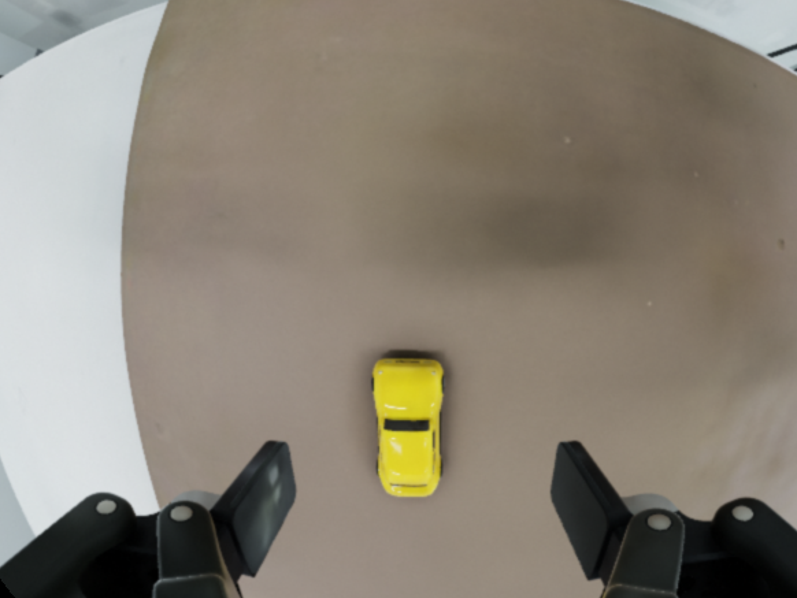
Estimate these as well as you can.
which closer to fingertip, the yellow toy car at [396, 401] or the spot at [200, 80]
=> yellow toy car at [396, 401]
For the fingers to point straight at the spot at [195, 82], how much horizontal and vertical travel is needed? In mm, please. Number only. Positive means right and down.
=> [-189, -198]
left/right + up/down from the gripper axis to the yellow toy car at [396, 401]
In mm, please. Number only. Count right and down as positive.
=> [-20, 32]
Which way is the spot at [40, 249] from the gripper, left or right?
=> left
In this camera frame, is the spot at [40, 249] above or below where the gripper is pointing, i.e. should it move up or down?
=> up
